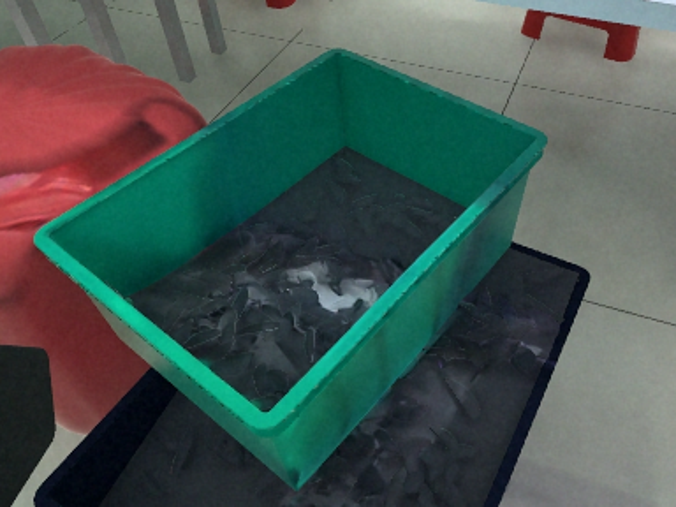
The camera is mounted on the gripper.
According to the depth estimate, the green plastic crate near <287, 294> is 0.865 m from the camera.
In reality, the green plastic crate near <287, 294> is 0.572 m wide.
